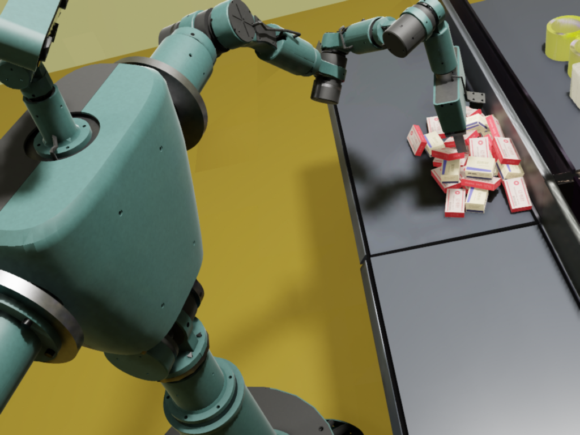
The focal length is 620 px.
The camera sees the point at 252,410 at a depth of 4.0 ft.
Between the point at 163,196 and the red white box seen at 484,182, the distance is 2.3 ft.
Relative to the camera, the red white box seen at 484,182 sits at a depth of 4.1 ft.
In the comparison between the cream box seen at 480,163 and the point at 363,103, the closer to the camera is the cream box seen at 480,163.
Measured in 3D, the distance from the point at 252,410 to the cream box seen at 480,163 is 2.2 ft.
The point at 127,149 is at a depth of 2.4 ft.
